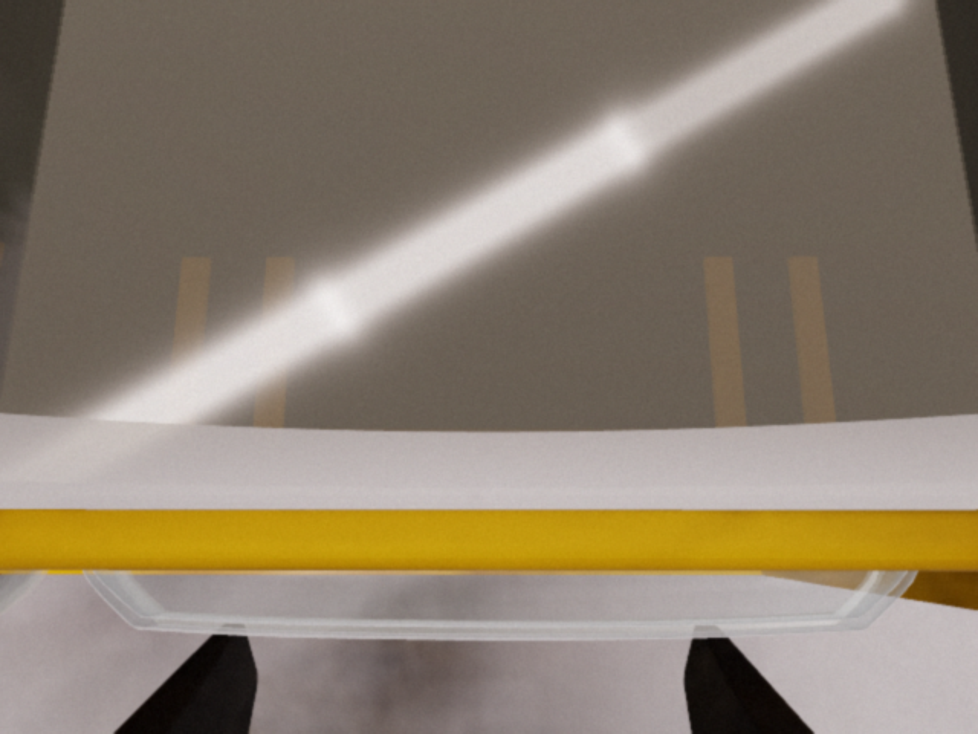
Tell me how to nudge the arm so it's aiming right at the spot at [16, 653]. Give it in millimetres. Say it as you would aloud.
left: one hundred twenty-two millimetres, down: sixty-seven millimetres
Give the horizontal offset in the image from the fingertips to the spot at [255, 724]. Give it in millimetres. Say it as you would aloud.
left: fifty-seven millimetres
Give me the side offset to the spot at [92, 705], measured from the fingertips. Give it in millimetres. Say it as you would aloud.
left: one hundred one millimetres
Is the gripper going to be short of the spot at [255, 724] even after moving 24 millimetres in the direction it points?
yes
What is the projected distance from the fingertips to the spot at [92, 705] along the approach direction in millimetres? Say it as you would aloud.
thirty-nine millimetres
On the wrist camera, does the arm need to shift up or down to be pointed dead at the spot at [92, 705]?
down
